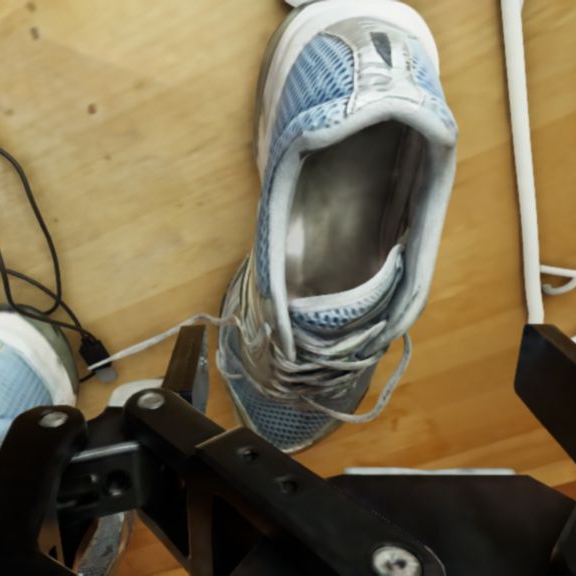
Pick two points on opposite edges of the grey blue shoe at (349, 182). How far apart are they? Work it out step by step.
Real size ≈ 21.7 cm
Edges: (229, 400), (431, 34)
Apparent size = √((431 − 229)² + (400 − 34)²) = 418 px
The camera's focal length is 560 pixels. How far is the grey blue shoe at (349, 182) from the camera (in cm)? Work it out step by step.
Depth = focal length × real size / apparent size = 560 × 21.7 / 418 = 29.1 cm
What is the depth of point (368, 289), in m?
0.218
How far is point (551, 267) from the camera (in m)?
0.327
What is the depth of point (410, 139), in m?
0.262
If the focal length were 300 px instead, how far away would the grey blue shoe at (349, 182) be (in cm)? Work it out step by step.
Depth = focal length × real size / apparent size = 300 × 21.7 / 418 = 15.6 cm
